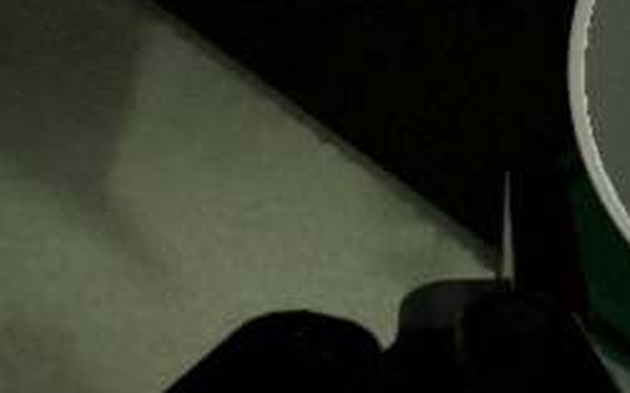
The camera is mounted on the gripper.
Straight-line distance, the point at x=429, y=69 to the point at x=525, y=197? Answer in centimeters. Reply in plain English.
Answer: Measured in 3D, the distance from the point at x=429, y=69 to the point at x=525, y=197 is 22.0 cm.
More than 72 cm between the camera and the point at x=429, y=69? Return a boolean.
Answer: False
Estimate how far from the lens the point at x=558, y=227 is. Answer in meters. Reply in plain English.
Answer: The depth of the point at x=558, y=227 is 0.147 m.
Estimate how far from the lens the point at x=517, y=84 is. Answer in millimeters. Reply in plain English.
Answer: The camera sees the point at x=517, y=84 at a depth of 370 mm.
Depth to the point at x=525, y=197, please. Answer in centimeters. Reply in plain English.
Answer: In camera coordinates, the point at x=525, y=197 has a depth of 15.5 cm.
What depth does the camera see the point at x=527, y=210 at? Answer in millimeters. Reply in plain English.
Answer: In camera coordinates, the point at x=527, y=210 has a depth of 152 mm.
